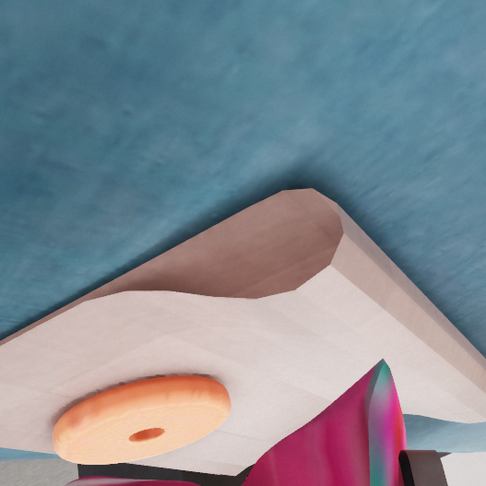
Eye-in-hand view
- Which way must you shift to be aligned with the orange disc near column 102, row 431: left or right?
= left
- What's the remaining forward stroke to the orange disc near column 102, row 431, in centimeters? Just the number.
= 11.5
